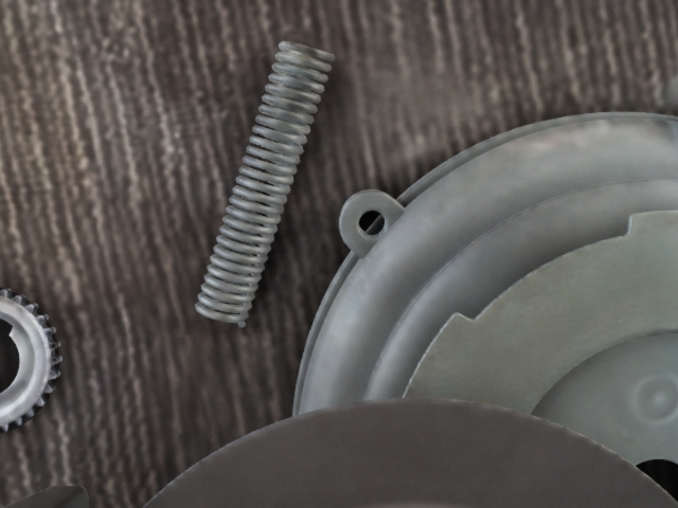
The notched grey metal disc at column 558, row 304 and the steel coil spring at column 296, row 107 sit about 2.7 in from each other.
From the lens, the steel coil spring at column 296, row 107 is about 6.5 in away.
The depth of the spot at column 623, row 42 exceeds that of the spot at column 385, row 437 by 3.0 in.
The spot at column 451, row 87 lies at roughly 6.9 in from the camera.
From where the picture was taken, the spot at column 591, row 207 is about 5.8 in away.
